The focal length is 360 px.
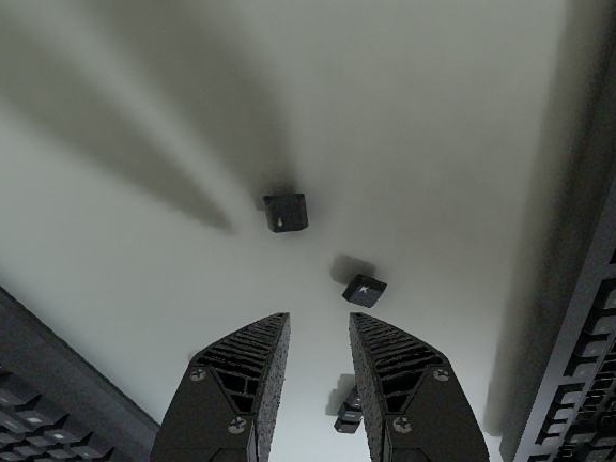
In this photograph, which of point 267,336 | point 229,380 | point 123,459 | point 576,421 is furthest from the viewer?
point 123,459

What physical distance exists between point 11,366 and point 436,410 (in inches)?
8.86

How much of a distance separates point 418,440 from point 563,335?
13.3 centimetres

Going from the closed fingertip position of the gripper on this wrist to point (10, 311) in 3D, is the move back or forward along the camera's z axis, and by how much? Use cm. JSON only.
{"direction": "forward", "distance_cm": 2.7}

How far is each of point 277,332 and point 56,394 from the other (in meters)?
0.171

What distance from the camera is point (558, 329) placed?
0.567 ft

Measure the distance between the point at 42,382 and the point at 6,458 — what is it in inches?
3.94

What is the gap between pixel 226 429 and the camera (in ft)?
0.301

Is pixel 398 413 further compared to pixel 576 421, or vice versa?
pixel 576 421

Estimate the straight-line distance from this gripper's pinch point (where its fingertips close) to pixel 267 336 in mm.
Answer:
37

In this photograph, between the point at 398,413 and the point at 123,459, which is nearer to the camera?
the point at 398,413

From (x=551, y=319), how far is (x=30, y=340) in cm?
27.3

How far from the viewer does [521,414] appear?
0.229 m

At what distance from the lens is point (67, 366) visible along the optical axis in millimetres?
216

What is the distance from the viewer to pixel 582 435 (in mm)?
232

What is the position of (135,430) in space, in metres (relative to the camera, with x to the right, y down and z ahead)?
(-0.120, 0.140, 0.256)

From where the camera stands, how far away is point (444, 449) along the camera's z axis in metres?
0.085

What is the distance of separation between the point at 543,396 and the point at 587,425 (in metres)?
0.060

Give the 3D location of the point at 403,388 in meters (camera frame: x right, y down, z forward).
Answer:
(0.030, 0.049, 0.111)

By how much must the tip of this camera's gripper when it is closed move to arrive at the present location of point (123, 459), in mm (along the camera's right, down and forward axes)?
(-137, 123, 98)

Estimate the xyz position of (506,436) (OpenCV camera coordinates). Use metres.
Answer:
(0.147, 0.153, 0.262)

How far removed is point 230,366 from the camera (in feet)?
0.381

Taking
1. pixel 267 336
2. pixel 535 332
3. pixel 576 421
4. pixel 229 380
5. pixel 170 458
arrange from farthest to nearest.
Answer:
pixel 576 421 → pixel 535 332 → pixel 267 336 → pixel 229 380 → pixel 170 458

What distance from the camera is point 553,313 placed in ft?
0.565

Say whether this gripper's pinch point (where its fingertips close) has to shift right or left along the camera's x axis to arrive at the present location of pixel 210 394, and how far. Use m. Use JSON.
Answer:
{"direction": "left", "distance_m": 0.033}

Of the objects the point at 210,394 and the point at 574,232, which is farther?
the point at 574,232

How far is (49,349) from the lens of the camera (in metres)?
0.208
